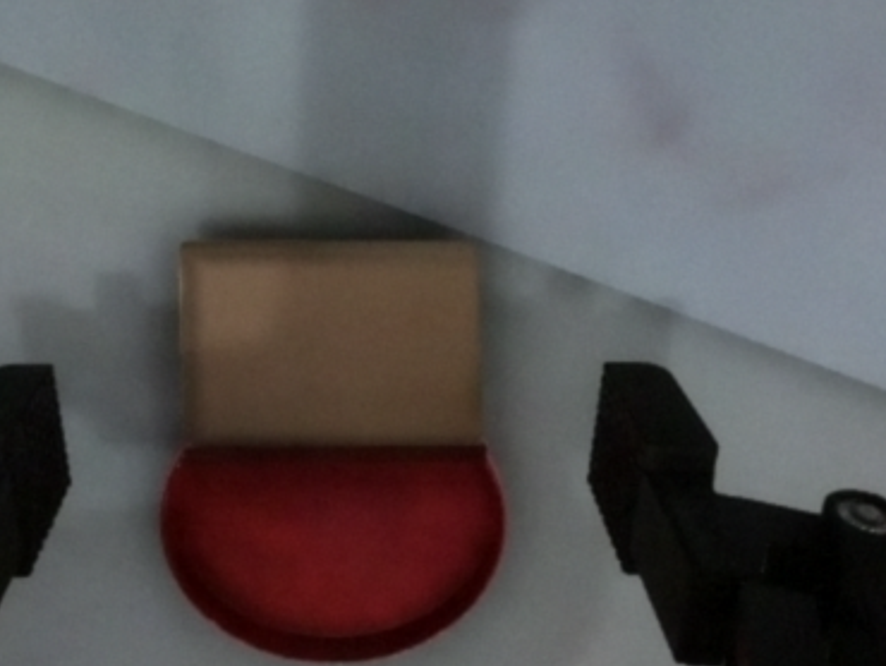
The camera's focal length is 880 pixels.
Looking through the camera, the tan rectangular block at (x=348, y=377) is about 13.1 cm away.
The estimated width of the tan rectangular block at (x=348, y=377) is 4.5 cm.
